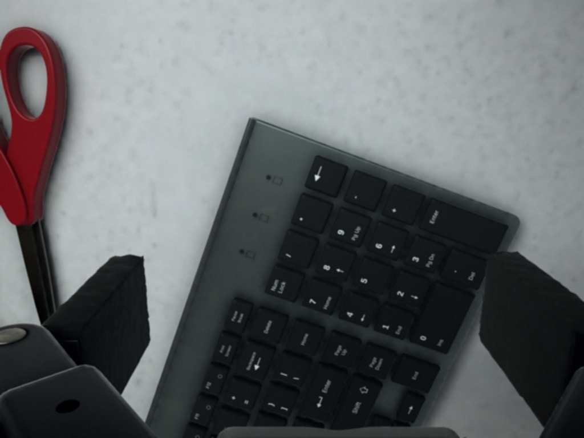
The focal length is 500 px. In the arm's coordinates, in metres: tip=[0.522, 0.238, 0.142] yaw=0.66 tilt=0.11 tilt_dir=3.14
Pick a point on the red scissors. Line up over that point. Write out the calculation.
Red scissors: pixel (27, 147)
Spot straight below the gripper: (322, 211)
Error right in the image ≈ -0.148 m
Error up in the image ≈ 0.028 m
Image right, in the arm's axes = (cos(yaw), sin(yaw)) = (cos(0.66), sin(0.66)) = (0.790, 0.613)
Image up, in the arm's axes = (-sin(yaw), cos(yaw)) = (-0.613, 0.790)
Move = error right · image right + error up · image up = -0.148 · (0.790, 0.613) + 0.028 · (-0.613, 0.790) = (-0.134, -0.069) m
Target = tip + move = (0.522, 0.238) + (-0.134, -0.069) = (0.388, 0.169) m
Distance to move = √((-0.134)² + (-0.069)²) = 0.151 m
Lined up before moving (within 0.02 m)? 0.151 ≥ 0.02, so no
